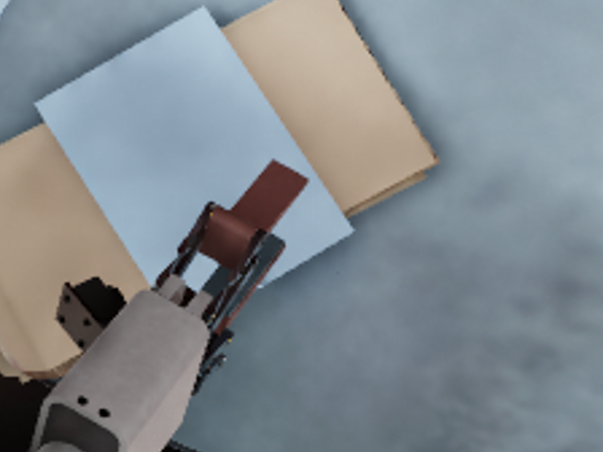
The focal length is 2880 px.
In the real scene, pixel (569,254) and pixel (246,219) are separated by 0.7 feet, point to point.
The depth of pixel (246,219) is 4.5 feet.
The camera's distance to pixel (432,73) comes out to 5.1 feet.
Straight-line distance, pixel (582,22) to pixel (432,73): 0.3 feet.
